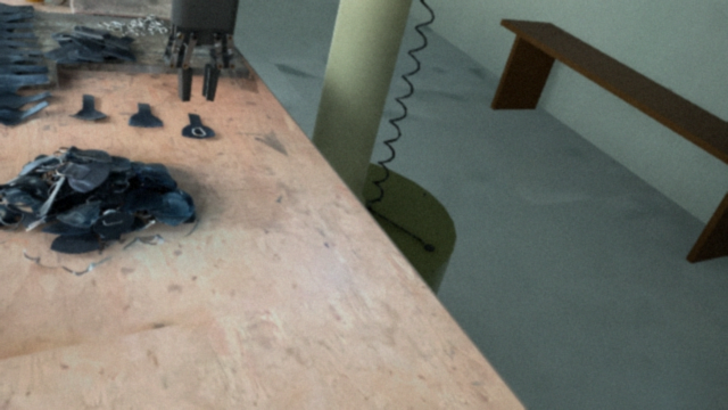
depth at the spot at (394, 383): 0.7 m
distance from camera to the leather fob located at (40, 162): 0.8 m
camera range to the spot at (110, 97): 1.1 m
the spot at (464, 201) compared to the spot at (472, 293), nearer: the spot at (472, 293)
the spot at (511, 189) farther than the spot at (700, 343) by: 0.6 m
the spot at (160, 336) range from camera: 0.7 m
